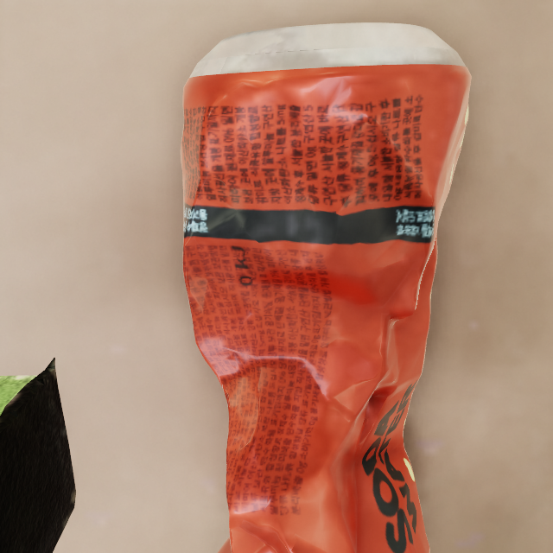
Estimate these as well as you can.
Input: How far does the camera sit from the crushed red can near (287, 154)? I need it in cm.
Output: 7.9 centimeters
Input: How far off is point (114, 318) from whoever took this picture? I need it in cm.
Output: 13.6 centimeters
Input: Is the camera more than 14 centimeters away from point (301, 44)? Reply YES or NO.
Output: NO
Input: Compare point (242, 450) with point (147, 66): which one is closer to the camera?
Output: point (242, 450)
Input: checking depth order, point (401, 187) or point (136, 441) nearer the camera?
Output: point (401, 187)
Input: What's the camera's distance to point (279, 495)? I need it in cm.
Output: 9.6 centimeters
